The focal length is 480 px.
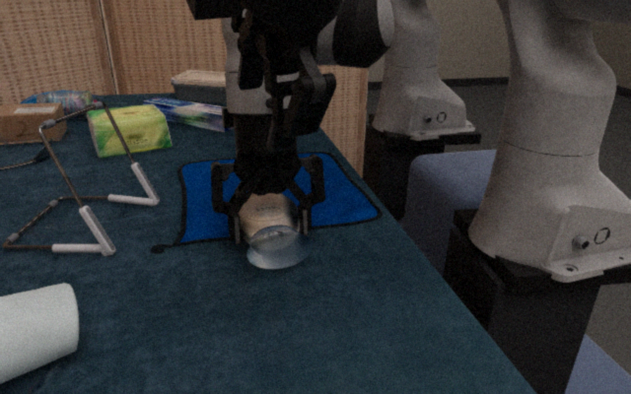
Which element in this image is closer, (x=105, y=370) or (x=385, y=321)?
(x=105, y=370)

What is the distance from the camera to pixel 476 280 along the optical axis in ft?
2.068

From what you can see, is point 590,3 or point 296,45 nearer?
point 296,45

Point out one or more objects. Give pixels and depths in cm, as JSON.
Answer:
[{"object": "metal wire stand", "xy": [105, 249], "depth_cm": 60.9}]

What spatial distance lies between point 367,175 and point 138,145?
1.696ft

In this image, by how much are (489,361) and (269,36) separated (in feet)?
1.173

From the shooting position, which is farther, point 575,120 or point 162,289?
point 162,289

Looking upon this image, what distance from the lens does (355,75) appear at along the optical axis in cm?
196.8

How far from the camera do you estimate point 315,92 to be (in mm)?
318

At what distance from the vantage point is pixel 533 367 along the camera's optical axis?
651 millimetres

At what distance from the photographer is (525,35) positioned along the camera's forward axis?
52.8 centimetres

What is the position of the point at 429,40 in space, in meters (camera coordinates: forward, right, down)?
(0.959, 0.225, -0.309)

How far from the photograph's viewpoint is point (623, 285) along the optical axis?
186.9 cm

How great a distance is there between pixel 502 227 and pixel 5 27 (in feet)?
4.932

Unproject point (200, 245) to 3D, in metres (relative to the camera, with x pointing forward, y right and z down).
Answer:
(0.642, -0.152, 0.065)

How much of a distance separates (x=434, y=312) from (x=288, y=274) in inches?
6.92

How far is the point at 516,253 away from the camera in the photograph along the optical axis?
583 millimetres

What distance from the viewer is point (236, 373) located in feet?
1.456
